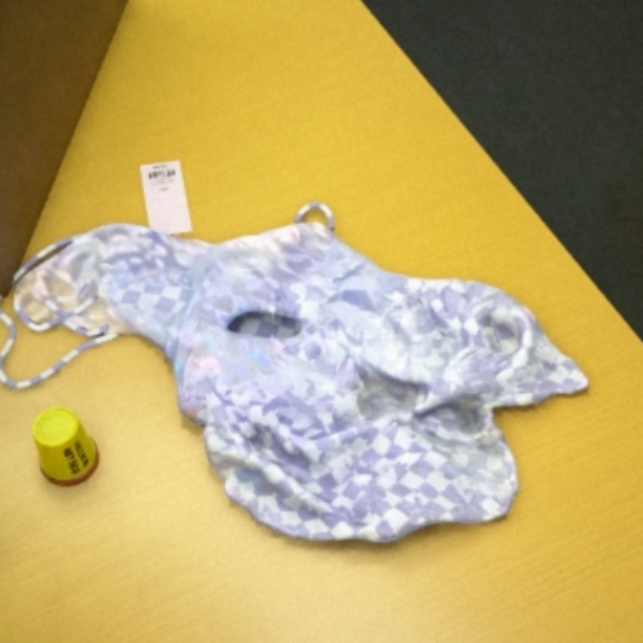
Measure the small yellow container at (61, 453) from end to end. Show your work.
Real span: about 6.2 cm
Endpoints: (52, 408), (75, 478)
Span in pixels = sqrt((75 - 52)^2 + (478 - 408)^2) = 74 px
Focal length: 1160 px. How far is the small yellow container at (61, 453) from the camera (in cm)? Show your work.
Distance from the camera = focal length * real span / span in pixels = 1160 * 6.2 / 74 = 97.2 cm
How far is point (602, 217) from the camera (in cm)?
212.7
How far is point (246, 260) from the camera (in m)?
1.065
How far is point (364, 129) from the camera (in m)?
1.218
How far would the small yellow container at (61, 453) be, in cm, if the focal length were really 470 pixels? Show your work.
Distance from the camera = focal length * real span / span in pixels = 470 * 6.2 / 74 = 39.4 cm
